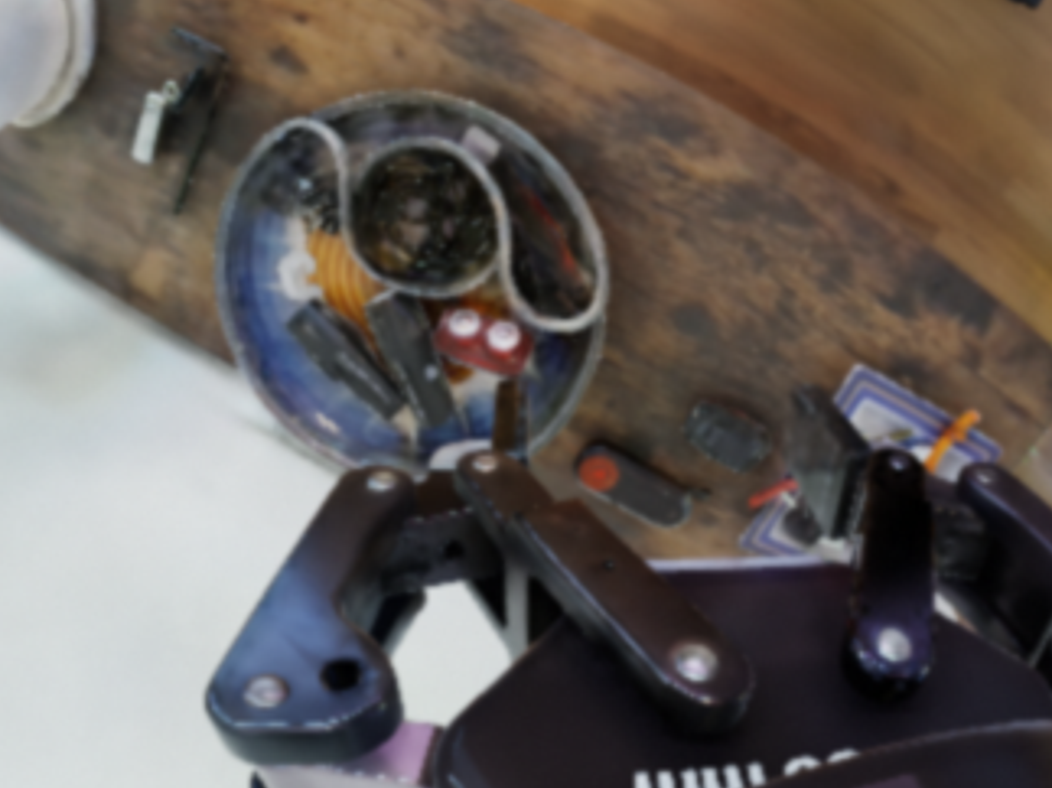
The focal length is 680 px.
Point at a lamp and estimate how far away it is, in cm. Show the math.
Pixel: (330, 350)
Opposite edges: (302, 306), (397, 413)
Size in the image = sqrt((397 - 302)^2 + (413 - 306)^2) = 143 px
True size: about 10.1 cm
Distance from the camera = focal length * true size / size in the image = 680 * 10.1 / 143 = 48.0 cm
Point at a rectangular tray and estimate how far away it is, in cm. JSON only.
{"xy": [874, 392], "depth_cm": 40.8}
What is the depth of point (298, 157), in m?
0.41
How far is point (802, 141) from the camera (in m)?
1.01
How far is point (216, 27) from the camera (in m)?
0.40
